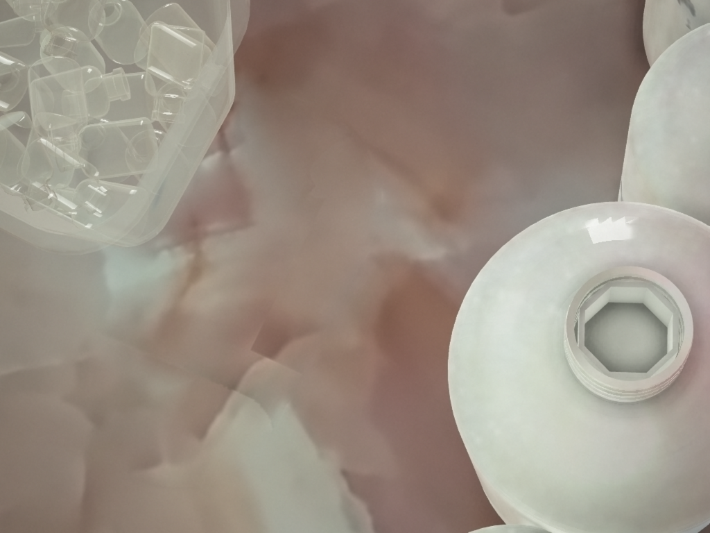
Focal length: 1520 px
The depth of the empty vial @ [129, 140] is 560 mm.
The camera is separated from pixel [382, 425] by 582 mm.
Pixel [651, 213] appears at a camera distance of 418 mm.
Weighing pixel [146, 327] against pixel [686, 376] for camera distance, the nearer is pixel [686, 376].
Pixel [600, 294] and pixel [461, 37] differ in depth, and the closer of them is pixel [600, 294].
